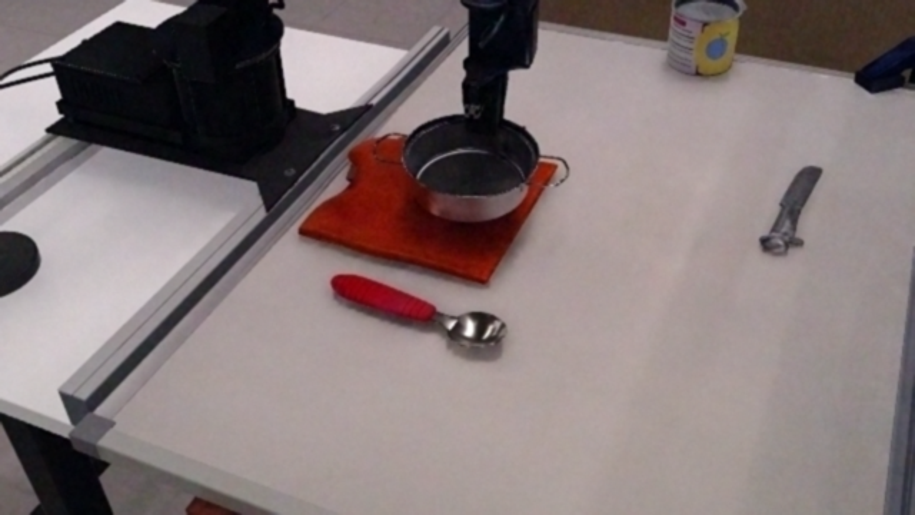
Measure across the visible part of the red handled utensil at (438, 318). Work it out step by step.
Actual size ≈ 12.7 cm
Endpoints: (331, 287), (503, 337)
Size in the image = √((503 - 331)² + (337 - 287)²) = 179 px
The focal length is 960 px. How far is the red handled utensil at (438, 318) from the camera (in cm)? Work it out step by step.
Distance = focal length × actual size / size in the image = 960 × 12.7 / 179 = 68.1 cm
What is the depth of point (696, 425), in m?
0.58
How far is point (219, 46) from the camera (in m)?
0.72
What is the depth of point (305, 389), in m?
0.61
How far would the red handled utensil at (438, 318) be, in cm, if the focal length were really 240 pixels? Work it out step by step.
Distance = focal length × actual size / size in the image = 240 × 12.7 / 179 = 17.0 cm
